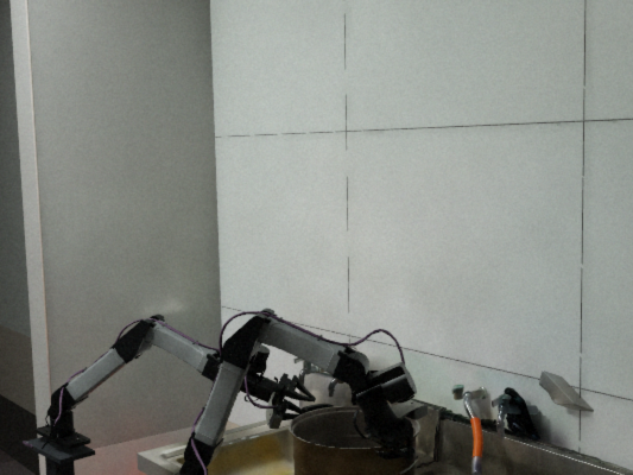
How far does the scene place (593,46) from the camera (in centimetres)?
192.3

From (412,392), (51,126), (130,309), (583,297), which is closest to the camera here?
(412,392)

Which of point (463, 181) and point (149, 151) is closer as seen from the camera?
point (463, 181)

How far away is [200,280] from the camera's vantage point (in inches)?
122.76

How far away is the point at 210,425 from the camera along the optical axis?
6.439 ft

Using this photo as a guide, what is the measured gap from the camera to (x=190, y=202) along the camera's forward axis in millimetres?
3073

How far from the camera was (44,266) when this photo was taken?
272.0 cm

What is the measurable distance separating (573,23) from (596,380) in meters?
0.793

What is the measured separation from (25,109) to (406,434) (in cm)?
157.2

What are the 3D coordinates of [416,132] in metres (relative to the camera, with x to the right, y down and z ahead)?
(0.264, -0.278, 2.358)

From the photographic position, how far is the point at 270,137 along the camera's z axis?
9.416 ft

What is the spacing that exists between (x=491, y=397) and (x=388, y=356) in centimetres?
37.2

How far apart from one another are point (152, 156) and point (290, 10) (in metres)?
0.670

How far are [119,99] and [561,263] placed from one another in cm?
153.8

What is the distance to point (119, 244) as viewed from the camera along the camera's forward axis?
2892mm

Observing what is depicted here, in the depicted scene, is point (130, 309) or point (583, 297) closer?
point (583, 297)

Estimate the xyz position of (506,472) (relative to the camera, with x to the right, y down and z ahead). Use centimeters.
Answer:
(46.1, 56.9, 216.1)

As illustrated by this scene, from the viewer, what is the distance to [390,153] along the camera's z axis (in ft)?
8.013

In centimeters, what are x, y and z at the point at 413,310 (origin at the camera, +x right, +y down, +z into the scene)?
(26.5, 19.9, 241.9)

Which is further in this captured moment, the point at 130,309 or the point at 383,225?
the point at 130,309

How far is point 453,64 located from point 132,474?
1719 mm

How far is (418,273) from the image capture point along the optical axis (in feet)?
7.853

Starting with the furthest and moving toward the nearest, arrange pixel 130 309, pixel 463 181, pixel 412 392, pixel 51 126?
1. pixel 130 309
2. pixel 51 126
3. pixel 463 181
4. pixel 412 392
